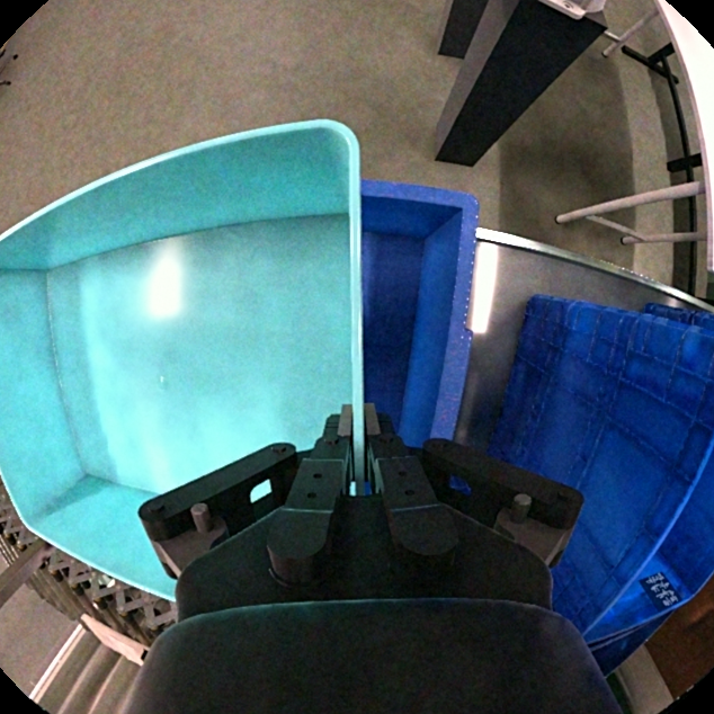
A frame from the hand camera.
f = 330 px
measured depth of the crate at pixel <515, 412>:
23.5 inches.
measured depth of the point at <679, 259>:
37.5 inches.
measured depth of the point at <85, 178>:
39.9 inches.
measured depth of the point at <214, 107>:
37.0 inches.
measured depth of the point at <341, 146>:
3.9 inches.
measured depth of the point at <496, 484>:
3.3 inches.
